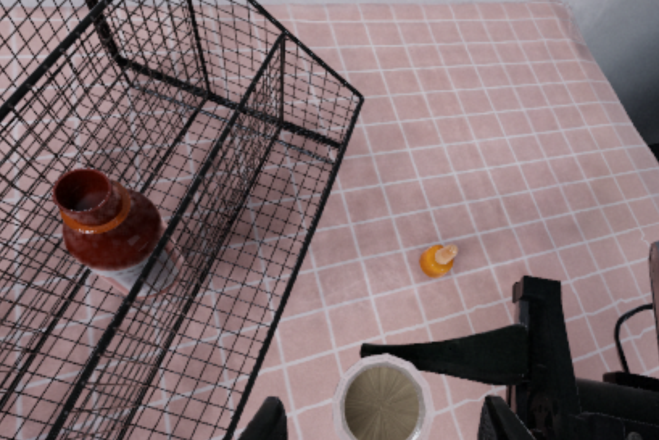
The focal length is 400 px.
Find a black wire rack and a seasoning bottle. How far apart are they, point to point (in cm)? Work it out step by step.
Black wire rack: pixel (16, 97), depth ~ 18.3 cm
Seasoning bottle: pixel (389, 416), depth ~ 15.0 cm
Difference in the image plane ~ 21.4 cm
Depth difference = 18.3 - 15.0 = 3.3 cm
Total distance = sqrt(difference in the image plane**2 + depth difference**2) = sqrt(21.4**2 + 3.3**2) = 21.7 cm
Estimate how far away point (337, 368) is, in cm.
36.1
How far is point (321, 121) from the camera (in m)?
0.46
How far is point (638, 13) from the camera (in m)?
0.78
